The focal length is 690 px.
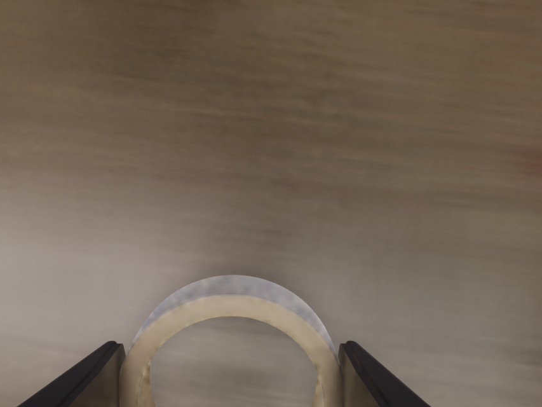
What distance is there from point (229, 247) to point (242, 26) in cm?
5.1

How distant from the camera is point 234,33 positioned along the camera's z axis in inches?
6.10

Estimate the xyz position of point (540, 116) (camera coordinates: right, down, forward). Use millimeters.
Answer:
(61, -20, 159)

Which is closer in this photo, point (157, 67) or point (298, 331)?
point (298, 331)

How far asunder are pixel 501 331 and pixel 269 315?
7.4 centimetres

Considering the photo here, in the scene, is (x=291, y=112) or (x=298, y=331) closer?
(x=298, y=331)

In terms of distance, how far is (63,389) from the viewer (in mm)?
94

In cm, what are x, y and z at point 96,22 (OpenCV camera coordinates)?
(-3.9, -4.1, 15.4)

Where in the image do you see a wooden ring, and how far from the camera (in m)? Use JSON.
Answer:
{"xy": [191, 306], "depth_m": 0.117}

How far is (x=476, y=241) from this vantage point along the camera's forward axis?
6.41 inches

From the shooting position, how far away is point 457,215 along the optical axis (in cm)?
16.2

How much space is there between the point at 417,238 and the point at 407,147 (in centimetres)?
2.2

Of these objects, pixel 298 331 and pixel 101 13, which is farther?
pixel 101 13

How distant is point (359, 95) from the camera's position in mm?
157

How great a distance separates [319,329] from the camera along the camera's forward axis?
0.121m

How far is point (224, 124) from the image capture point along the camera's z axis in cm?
15.8

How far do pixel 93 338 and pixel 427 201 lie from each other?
8.5 cm

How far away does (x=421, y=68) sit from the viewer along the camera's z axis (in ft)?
0.515
